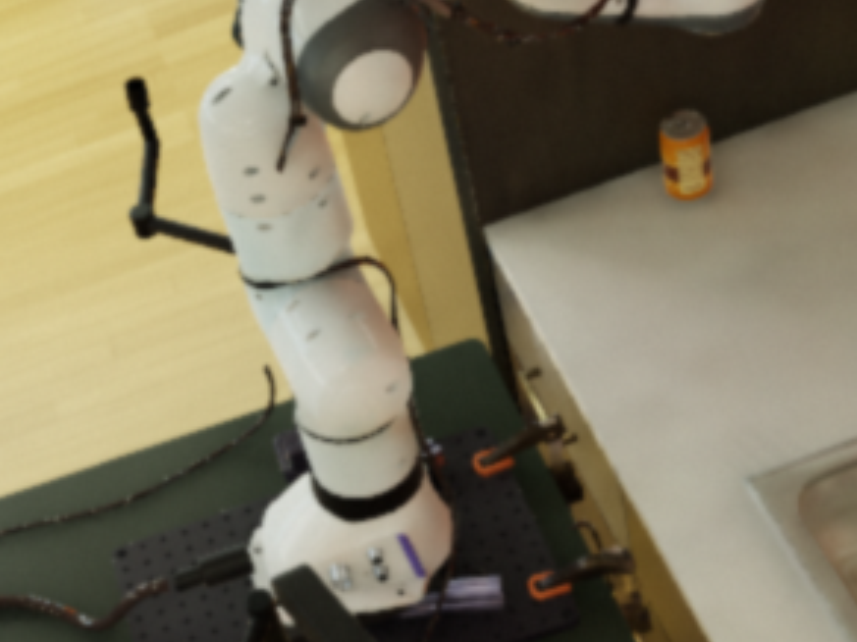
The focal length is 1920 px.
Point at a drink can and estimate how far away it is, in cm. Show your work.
Location: (684, 157)
Opposite edges: (682, 112), (689, 199)
Apparent span = √((689 - 682)² + (199 - 112)²) = 87 px
Physical span ≈ 10.9 cm
Distance from the camera = focal length · physical span / apparent span = 1920 · 10.9 / 87 = 240.6 cm
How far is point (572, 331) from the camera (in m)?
2.29
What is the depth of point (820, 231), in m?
2.29
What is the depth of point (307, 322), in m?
1.76
